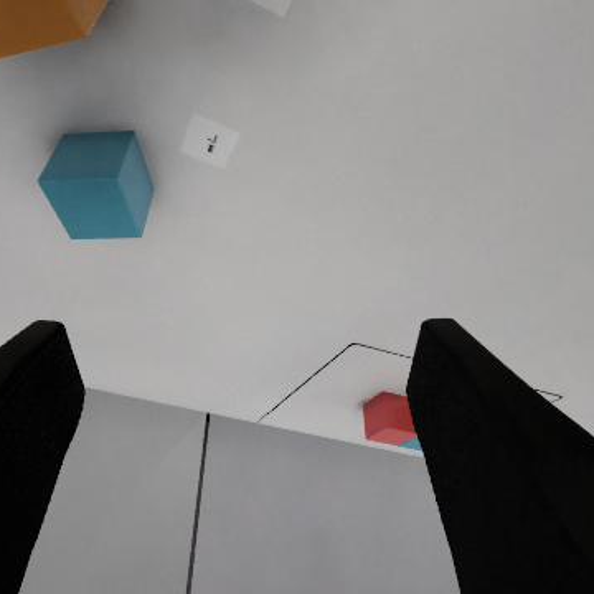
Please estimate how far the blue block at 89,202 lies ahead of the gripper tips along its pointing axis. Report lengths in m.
That'd be 0.141 m.
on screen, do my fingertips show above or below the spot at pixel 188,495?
The fingertips appear above the spot at pixel 188,495 in the image.
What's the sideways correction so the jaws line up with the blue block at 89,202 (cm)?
8.3 cm left or so.
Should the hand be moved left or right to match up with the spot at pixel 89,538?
The spot at pixel 89,538? left.
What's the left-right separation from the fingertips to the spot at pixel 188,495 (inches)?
My estimate is 3.0 in left.
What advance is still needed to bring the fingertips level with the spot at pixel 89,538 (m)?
Approximately 0.144 m.
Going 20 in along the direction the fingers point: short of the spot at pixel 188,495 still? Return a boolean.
False
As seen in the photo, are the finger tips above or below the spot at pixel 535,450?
In the photo, the finger tips are above the spot at pixel 535,450.
